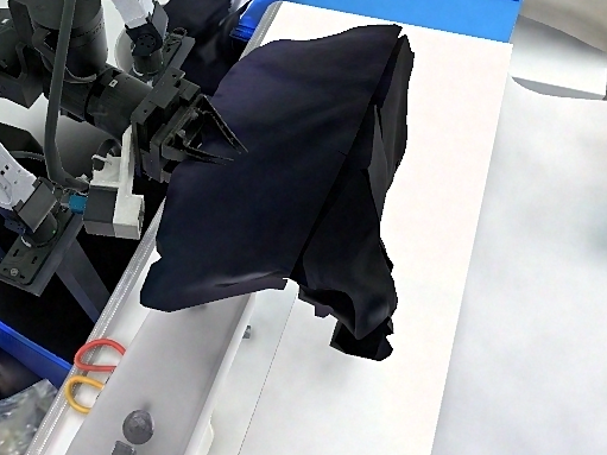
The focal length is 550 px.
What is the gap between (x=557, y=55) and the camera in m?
1.893

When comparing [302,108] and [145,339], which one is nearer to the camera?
[302,108]

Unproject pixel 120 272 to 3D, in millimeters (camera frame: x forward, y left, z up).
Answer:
(1696, 591, -146)

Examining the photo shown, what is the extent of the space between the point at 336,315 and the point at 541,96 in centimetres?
103.9

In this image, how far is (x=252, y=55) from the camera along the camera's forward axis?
545mm

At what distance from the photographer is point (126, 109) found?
0.443 m

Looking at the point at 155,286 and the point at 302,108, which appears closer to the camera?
the point at 155,286

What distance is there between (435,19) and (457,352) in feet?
2.530

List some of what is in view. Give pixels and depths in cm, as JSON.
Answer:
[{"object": "sewing machine", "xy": [203, 373], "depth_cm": 61.3}]

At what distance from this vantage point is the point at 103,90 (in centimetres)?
44.4

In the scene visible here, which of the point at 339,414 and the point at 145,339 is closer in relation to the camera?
the point at 145,339

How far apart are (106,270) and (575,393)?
1269mm

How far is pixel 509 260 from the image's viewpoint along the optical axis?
112.4cm

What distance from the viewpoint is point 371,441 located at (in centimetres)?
81.5

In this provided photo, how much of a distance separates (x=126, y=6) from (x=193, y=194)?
0.701 metres

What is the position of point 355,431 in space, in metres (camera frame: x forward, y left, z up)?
(0.819, -0.065, -0.284)

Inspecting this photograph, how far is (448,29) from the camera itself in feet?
4.307

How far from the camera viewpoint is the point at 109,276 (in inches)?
66.43
